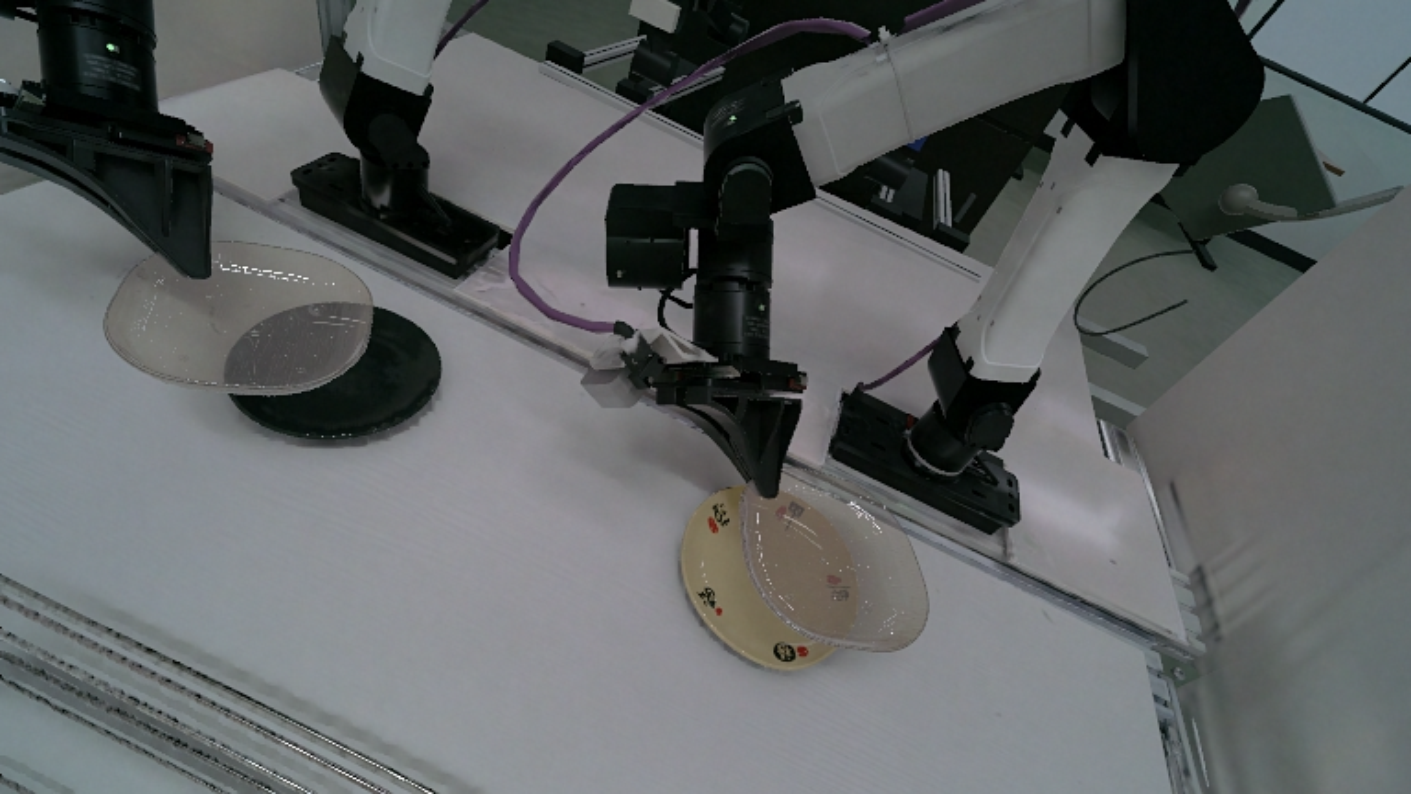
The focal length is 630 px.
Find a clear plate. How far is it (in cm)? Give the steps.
Position in the image: (831, 563)
Edge pixels: (800, 468), (860, 650)
Size in the image = √((860 - 800)² + (650 - 468)²) = 192 px
True size ≈ 14.5 cm
Depth = focal length × true size / size in the image = 630 × 14.5 / 192 = 47.6 cm
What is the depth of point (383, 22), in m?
0.506
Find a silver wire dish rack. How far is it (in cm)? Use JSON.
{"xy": [362, 763], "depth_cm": 27.0}
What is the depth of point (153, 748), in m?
0.337
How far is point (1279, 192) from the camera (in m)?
0.618
